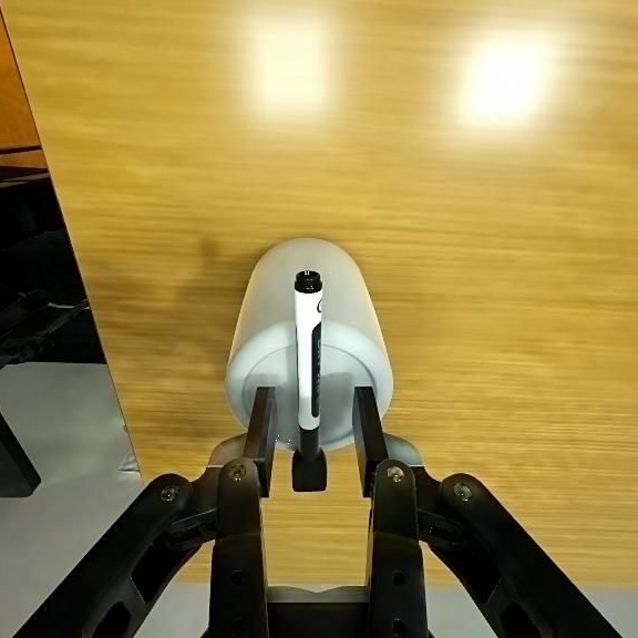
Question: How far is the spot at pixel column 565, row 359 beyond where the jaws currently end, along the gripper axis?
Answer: 0.132 m

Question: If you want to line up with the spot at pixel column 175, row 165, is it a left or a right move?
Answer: left

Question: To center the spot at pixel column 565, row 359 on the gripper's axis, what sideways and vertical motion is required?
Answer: right: 0.226 m and down: 0.073 m

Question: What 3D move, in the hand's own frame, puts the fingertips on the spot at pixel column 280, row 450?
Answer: left: 0.034 m, down: 0.188 m and forward: 0.128 m

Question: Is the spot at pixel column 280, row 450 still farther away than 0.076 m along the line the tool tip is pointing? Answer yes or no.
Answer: yes

